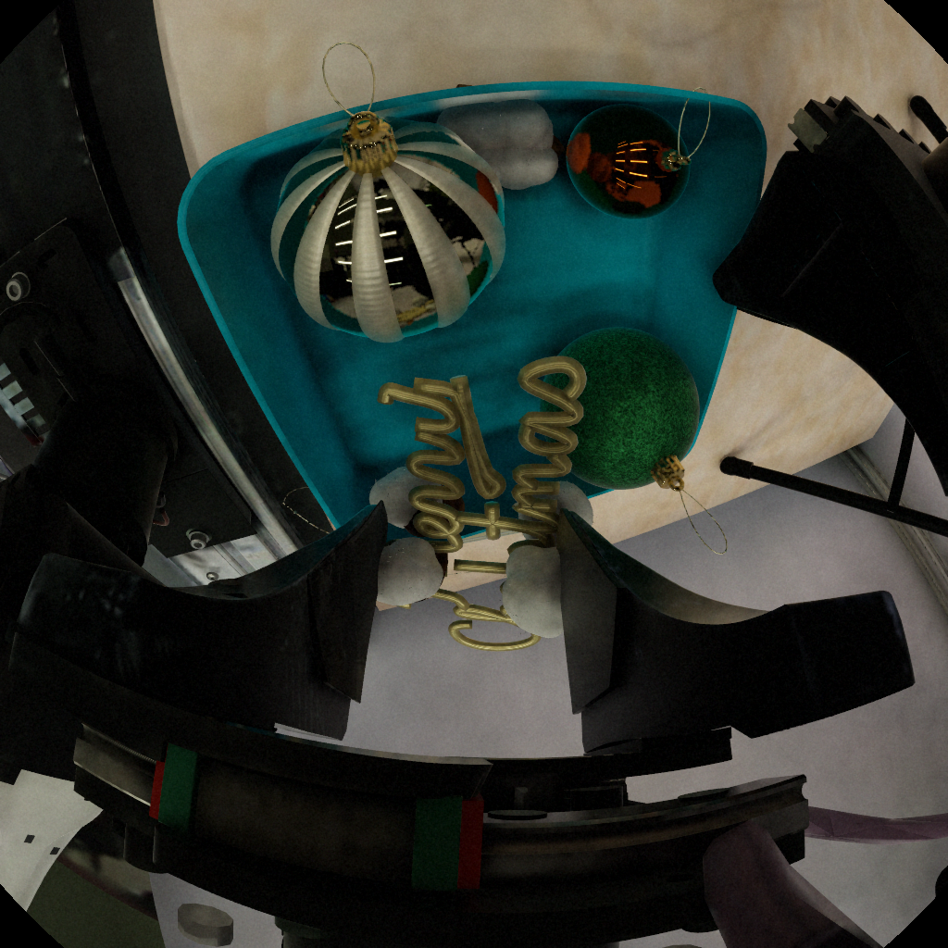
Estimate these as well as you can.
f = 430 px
Would lining up on the shiny ball ornament @ (630, 165) mean heading right? True or false? Answer: True
From the wrist camera, does the green ornament @ (635, 369) show up left or right of the gripper? Use a full sentence. Answer: To center on the green ornament @ (635, 369), the arm must translate right.
Robot, how far forward along the tool axis is the green ornament @ (635, 369) from your fingertips? Report lengths in cm. Use a full sentence. Answer: Moving straight along its axis, the tool tip reaches the level of the green ornament @ (635, 369) after 5.2 centimetres.
